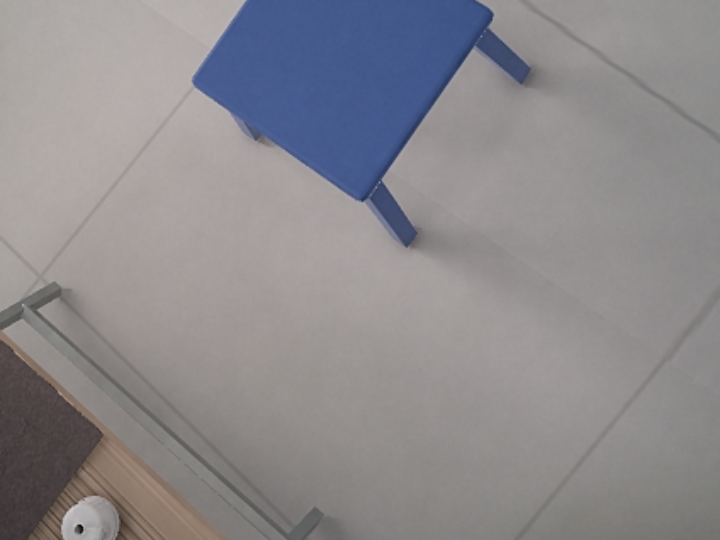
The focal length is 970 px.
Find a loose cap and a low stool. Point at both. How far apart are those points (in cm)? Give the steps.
Loose cap: pixel (101, 527), depth: about 85.7 cm
Low stool: pixel (301, 63), depth: about 118.8 cm
Gap across the image: about 47.7 cm
Depth gap = 118.8 - 85.7 = 33.1 cm
Straight-line distance = sqrt(gap across the image^2 + depth gap^2) = sqrt(47.7^2 + 33.1^2) = 58.1 cm
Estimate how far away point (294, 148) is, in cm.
117.2
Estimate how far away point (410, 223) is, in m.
1.355
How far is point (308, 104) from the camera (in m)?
1.177
